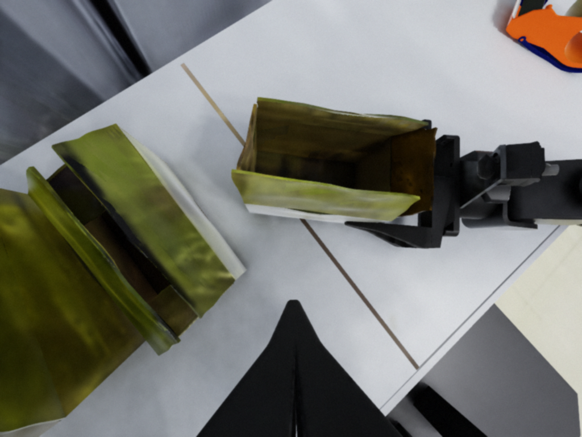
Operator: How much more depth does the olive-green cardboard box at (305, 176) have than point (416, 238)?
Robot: approx. 69 mm
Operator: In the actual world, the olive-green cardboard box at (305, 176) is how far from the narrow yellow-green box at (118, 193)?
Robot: approx. 194 mm
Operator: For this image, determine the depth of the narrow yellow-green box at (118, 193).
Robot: approx. 172 mm
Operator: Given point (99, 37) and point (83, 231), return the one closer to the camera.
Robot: point (83, 231)
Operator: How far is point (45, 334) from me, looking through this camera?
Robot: approx. 155 mm
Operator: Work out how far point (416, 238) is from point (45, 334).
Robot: approx. 292 mm
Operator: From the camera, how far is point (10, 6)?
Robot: approx. 197 mm
